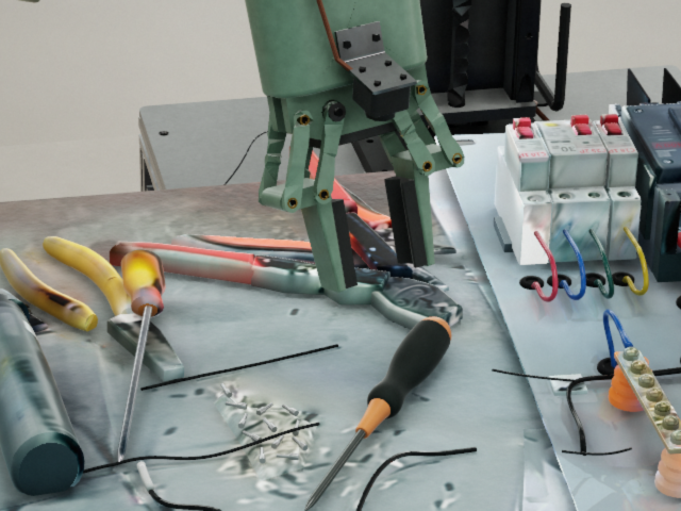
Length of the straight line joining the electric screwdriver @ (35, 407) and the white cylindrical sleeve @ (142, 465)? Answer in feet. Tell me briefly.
Roughly 0.2 feet.
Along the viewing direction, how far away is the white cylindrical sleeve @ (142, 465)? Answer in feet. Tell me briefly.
The white cylindrical sleeve @ (142, 465) sits about 4.4 feet away.
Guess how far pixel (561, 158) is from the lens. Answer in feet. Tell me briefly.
Close to 4.9 feet.
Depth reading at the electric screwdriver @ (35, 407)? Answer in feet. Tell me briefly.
It's 4.4 feet away.
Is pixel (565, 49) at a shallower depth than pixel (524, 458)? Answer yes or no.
No
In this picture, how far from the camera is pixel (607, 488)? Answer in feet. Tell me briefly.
Around 4.3 feet.
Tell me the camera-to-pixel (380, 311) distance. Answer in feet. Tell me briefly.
Maybe 4.9 feet.
